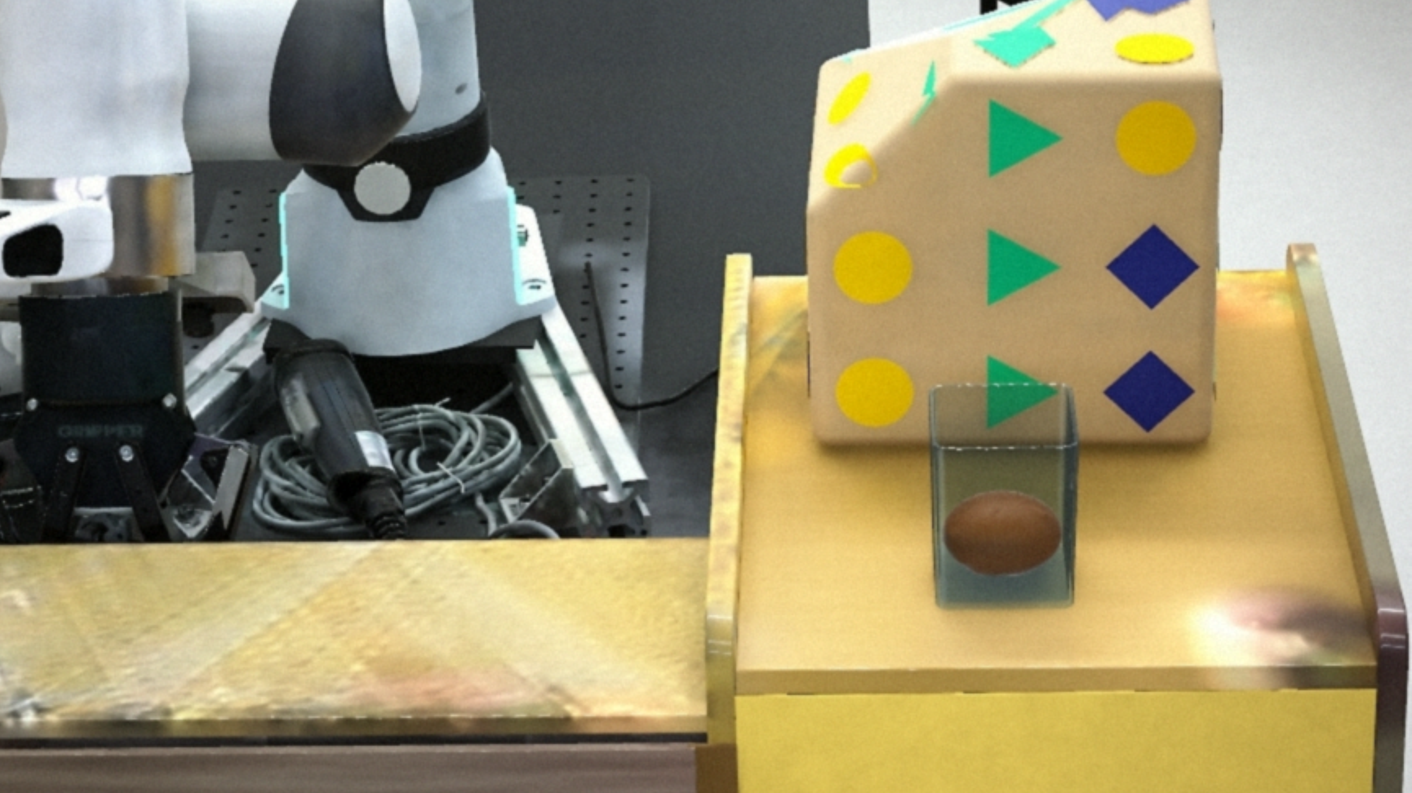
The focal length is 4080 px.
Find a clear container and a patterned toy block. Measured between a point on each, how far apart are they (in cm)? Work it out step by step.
Clear container: pixel (993, 555), depth ≈ 167.9 cm
Patterned toy block: pixel (1084, 270), depth ≈ 177.9 cm
Difference in the image plane ≈ 12.9 cm
Depth difference = 177.9 - 167.9 = 10.0 cm
Total distance = √(difference in the image plane² + depth difference²) = √(12.9² + 10.0²) = 16.3 cm
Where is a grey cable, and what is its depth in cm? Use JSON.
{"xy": [456, 426], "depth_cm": 247.8}
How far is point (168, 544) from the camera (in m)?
1.82
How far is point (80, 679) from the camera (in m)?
1.72
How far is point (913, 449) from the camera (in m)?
1.82
